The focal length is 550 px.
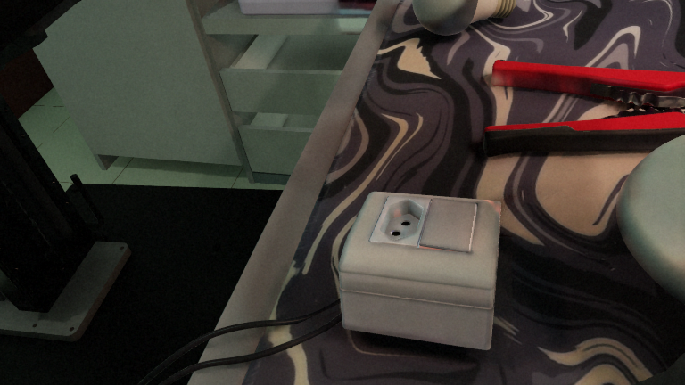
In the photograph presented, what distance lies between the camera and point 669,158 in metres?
0.244

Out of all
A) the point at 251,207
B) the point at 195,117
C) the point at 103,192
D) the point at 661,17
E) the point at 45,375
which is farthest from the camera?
the point at 195,117

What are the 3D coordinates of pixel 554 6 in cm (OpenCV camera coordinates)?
(19.2, -16.9, 49.6)

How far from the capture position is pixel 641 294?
26.9 cm

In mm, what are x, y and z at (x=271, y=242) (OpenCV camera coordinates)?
(-43, 31, 331)

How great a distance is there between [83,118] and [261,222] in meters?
0.898

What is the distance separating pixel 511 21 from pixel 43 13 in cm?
38.0

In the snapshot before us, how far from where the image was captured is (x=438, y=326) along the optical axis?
240 mm

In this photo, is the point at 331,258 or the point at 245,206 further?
the point at 245,206

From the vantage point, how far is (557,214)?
1.030ft

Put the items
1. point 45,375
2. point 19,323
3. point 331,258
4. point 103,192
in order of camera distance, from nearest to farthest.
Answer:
point 331,258
point 45,375
point 19,323
point 103,192

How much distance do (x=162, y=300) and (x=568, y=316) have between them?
65.0 centimetres

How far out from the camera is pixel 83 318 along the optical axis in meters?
0.767

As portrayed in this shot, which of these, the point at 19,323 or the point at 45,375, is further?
the point at 19,323

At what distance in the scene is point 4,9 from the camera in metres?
0.364

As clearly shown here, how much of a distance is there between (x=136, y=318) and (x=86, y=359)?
8.1cm

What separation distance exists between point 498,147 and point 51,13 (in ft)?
1.152

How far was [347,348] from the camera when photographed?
26.8cm

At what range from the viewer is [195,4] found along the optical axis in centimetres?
118.3

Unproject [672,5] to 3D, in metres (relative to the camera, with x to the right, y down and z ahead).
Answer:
(0.282, -0.159, 0.466)

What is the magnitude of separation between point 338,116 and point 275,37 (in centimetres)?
118.8

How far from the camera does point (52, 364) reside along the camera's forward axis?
73.6cm

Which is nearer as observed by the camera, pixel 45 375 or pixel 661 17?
pixel 661 17
